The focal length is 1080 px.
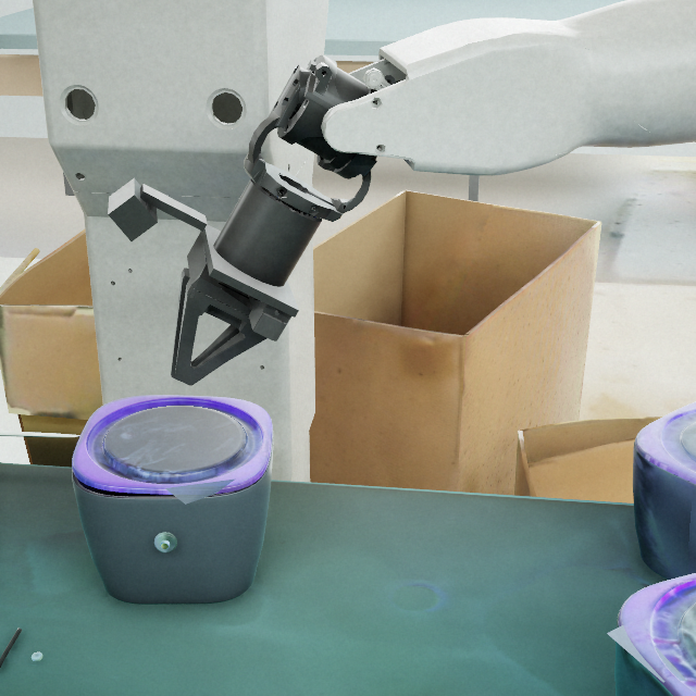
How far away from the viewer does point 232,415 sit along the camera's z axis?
2.784 ft

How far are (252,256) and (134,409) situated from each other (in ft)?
0.627

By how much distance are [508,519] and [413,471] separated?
639mm

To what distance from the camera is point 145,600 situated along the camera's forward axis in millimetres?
793

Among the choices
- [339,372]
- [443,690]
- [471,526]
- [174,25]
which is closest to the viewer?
[443,690]

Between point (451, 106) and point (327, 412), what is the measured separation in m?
0.921

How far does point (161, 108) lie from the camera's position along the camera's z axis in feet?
2.810

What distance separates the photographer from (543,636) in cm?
76.5

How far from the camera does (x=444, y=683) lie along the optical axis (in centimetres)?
72.1

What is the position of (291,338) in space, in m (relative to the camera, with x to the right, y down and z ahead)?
(-0.052, -0.009, 1.011)

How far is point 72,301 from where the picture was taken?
89.78 inches

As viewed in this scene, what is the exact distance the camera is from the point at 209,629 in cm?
77.3

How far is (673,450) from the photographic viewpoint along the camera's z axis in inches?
31.50

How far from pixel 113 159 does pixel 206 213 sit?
96mm

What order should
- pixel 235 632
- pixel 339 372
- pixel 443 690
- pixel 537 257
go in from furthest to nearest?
pixel 537 257
pixel 339 372
pixel 235 632
pixel 443 690

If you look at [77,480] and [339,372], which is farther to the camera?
[339,372]

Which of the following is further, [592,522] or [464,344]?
[464,344]

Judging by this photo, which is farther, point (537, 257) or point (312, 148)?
point (537, 257)

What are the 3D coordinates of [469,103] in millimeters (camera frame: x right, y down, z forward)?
(78, -157, 699)

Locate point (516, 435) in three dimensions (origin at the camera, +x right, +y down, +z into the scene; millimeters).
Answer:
(266, 138, 1715)

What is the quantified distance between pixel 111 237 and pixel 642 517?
20.18 inches

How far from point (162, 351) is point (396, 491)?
0.255 metres

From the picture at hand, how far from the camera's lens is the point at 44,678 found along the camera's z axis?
28.59 inches
